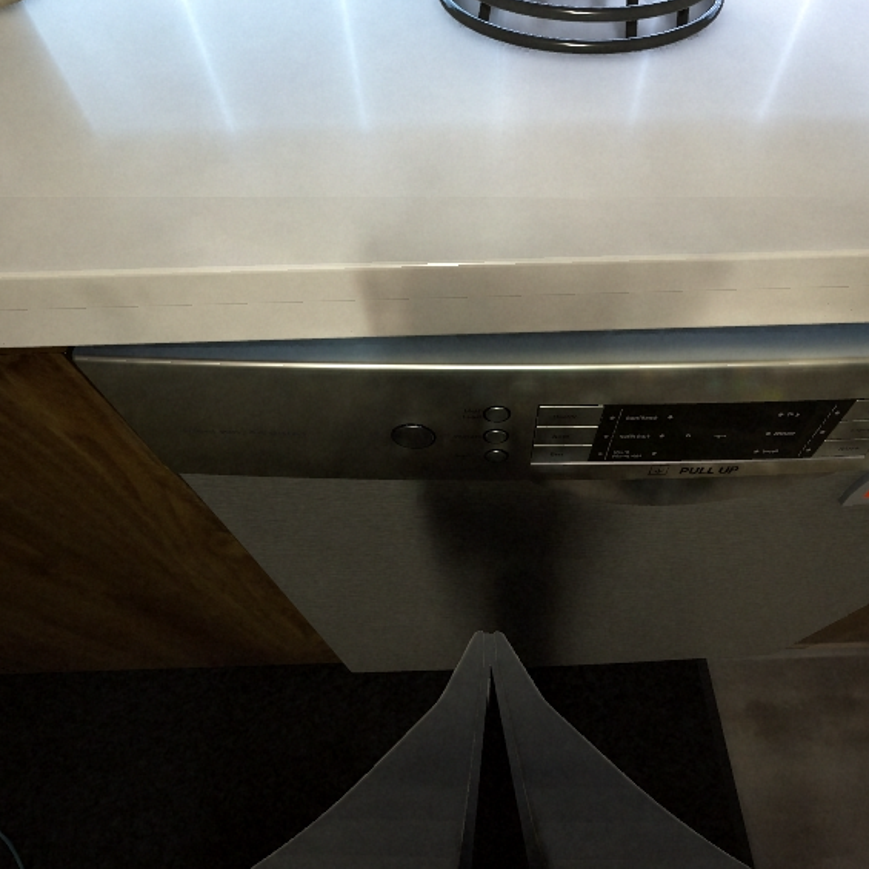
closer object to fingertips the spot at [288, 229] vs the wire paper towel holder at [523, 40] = The spot at [288, 229].
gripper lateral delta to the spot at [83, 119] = Left: 18.6 cm.
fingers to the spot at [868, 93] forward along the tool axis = 25.0 cm.
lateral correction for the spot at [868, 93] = Right.
